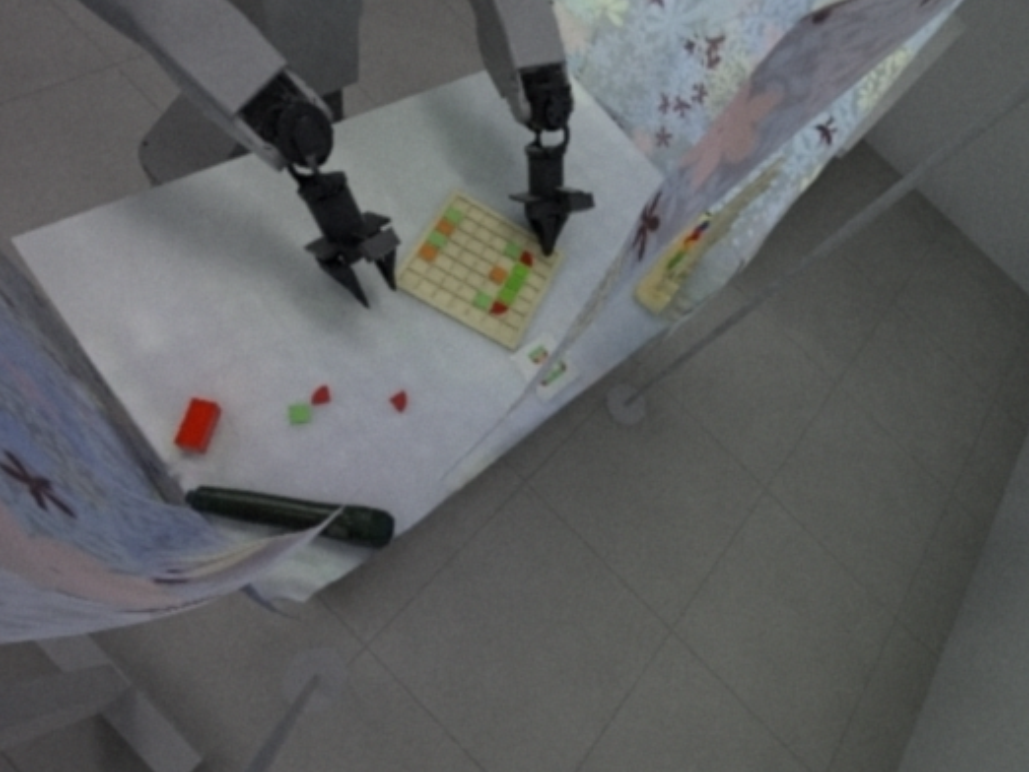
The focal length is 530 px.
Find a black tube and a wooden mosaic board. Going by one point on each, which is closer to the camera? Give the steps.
Black tube: at (251, 507), depth: about 62.6 cm
Wooden mosaic board: at (454, 268), depth: about 85.6 cm
Compare the depths: 62.6 < 85.6
Answer: black tube
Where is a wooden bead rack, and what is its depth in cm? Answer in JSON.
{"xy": [653, 298], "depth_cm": 93.1}
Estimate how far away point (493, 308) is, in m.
0.848
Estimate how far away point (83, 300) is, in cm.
68.7
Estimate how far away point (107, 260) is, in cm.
71.2
